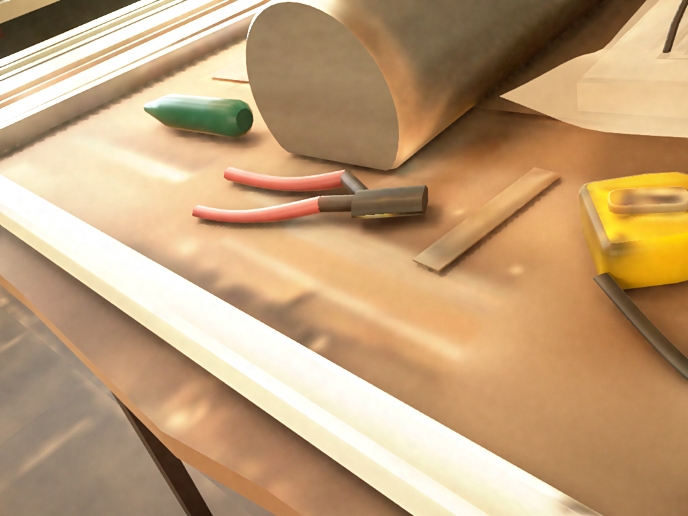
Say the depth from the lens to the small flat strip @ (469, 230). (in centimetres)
Approx. 35.3 cm
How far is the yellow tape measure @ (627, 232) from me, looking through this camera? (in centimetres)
Approx. 28.9 cm
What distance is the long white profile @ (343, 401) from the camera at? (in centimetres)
Approx. 23.8 cm
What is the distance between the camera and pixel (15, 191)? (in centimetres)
Approx. 46.1 cm
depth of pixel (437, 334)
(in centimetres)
Approx. 29.9 cm
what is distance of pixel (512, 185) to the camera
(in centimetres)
Approx. 38.1 cm
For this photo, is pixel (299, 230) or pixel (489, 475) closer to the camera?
Pixel (489, 475)
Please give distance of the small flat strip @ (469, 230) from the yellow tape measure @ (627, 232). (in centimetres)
Approx. 8.6 cm
